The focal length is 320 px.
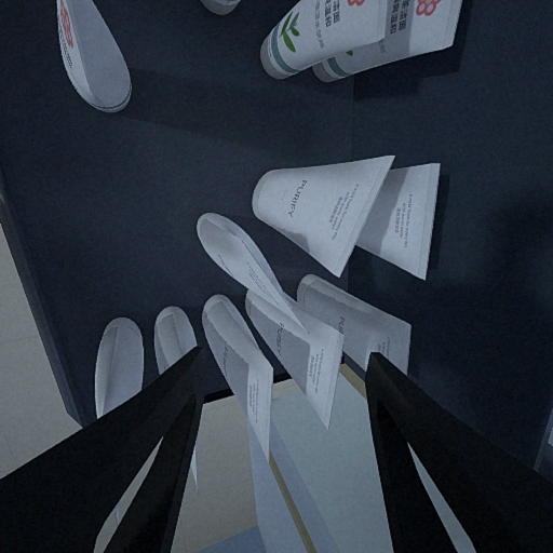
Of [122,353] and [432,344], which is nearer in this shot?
[122,353]

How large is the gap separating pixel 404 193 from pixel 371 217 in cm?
3.4

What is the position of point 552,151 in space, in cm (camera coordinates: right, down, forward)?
(15.9, -7.2, 18.5)

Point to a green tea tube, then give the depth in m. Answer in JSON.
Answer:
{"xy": [348, 27], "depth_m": 0.193}

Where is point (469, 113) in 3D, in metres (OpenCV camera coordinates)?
(0.136, -0.115, 0.226)

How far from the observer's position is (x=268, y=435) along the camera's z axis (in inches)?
8.62

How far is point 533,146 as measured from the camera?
0.19 metres

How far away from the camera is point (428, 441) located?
0.212 ft

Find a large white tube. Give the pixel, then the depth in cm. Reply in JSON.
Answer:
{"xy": [252, 271], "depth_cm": 19.7}

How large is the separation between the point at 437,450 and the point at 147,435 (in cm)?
5.8

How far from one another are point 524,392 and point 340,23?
274 millimetres

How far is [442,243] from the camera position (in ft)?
0.88

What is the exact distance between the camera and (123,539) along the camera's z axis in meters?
0.08

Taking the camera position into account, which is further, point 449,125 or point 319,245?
point 449,125

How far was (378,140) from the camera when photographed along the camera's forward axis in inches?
12.41

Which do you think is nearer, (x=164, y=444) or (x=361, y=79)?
(x=164, y=444)

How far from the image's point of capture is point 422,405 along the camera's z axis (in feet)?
0.24

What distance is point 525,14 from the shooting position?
0.18 m

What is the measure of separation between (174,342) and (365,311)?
163 millimetres
